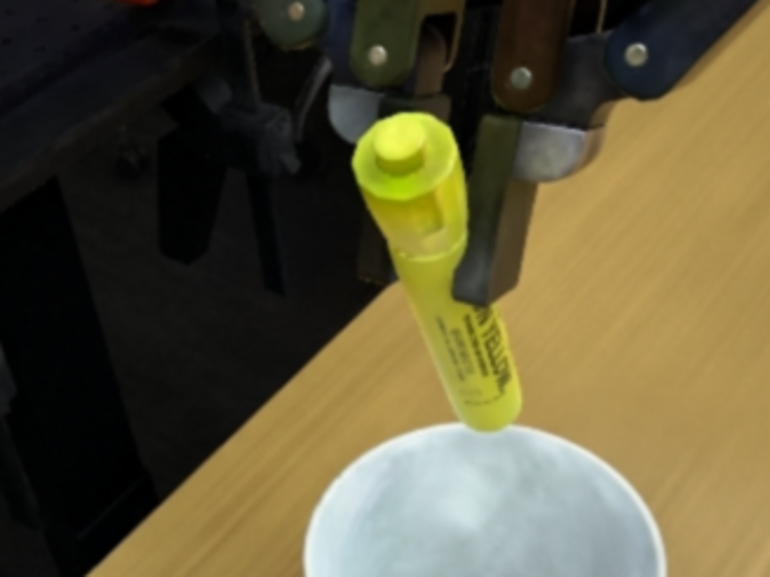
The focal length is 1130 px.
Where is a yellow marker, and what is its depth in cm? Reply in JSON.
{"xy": [489, 406], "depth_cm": 27.4}
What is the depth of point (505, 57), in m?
0.200
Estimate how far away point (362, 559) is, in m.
0.343
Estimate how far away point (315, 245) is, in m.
1.804
